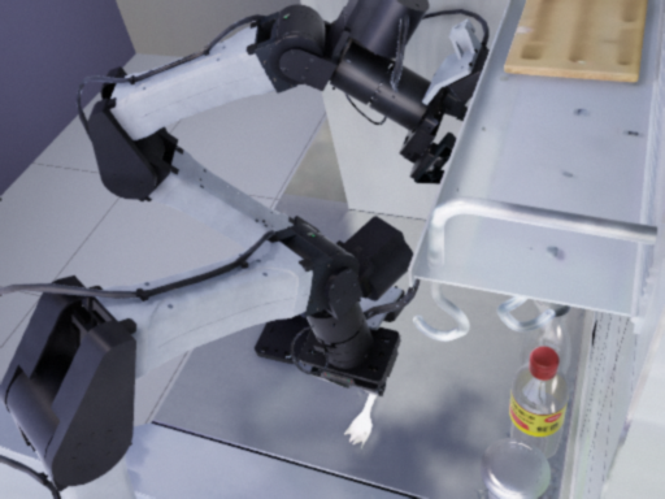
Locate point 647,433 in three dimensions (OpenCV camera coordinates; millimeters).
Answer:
(160, 94, 350)

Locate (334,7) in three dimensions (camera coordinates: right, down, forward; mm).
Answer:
(2, -307, 871)

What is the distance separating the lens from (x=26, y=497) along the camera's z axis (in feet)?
3.479

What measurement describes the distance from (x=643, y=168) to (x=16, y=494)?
103.1cm

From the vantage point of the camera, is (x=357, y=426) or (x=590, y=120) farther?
(x=357, y=426)

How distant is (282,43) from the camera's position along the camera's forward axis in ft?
2.260

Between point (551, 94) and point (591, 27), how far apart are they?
8.6 centimetres

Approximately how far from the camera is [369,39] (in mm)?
695

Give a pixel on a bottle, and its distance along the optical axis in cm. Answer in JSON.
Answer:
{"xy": [544, 406], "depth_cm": 71.9}

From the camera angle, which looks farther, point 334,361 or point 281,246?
point 334,361

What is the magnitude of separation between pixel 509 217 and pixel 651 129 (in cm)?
16.8

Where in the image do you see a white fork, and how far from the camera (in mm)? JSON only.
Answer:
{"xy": [355, 429], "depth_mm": 891}

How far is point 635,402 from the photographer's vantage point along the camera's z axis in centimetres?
33.1

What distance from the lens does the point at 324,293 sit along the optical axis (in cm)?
62.8

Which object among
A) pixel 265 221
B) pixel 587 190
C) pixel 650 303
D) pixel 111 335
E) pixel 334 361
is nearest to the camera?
pixel 650 303

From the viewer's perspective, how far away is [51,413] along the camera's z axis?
0.489 meters

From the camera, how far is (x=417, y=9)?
67.2cm

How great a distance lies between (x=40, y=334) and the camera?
19.86 inches

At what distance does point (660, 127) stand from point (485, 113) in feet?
0.425
